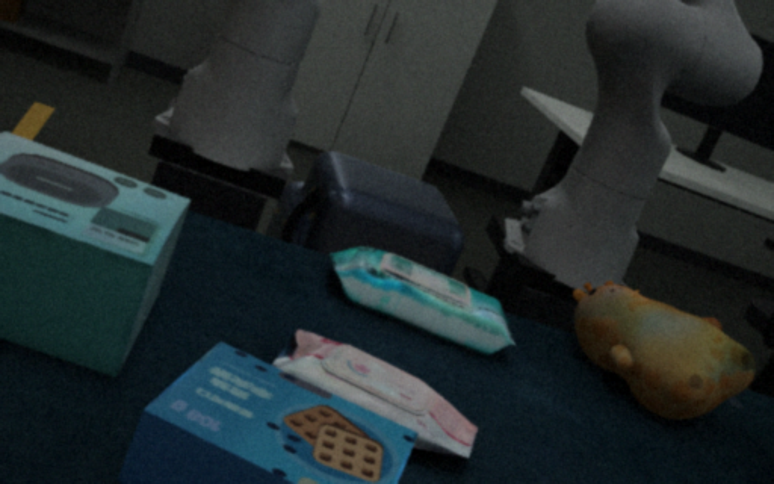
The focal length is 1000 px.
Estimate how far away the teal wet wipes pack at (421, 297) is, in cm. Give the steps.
Real span ≈ 20.1 cm
Edge pixels: (332, 262), (512, 334)
Apparent span = sqrt((512 - 332)^2 + (334 - 262)^2) = 194 px
Distance = focal length * real span / apparent span = 1000 * 20.1 / 194 = 103.6 cm
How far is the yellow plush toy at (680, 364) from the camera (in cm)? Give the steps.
Real span ≈ 19.5 cm
Edge pixels: (574, 324), (744, 388)
Apparent span = sqrt((744 - 574)^2 + (388 - 324)^2) = 182 px
Distance = focal length * real span / apparent span = 1000 * 19.5 / 182 = 107.1 cm
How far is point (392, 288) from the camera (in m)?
1.026
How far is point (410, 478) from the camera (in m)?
0.767
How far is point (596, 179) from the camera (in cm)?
131.6
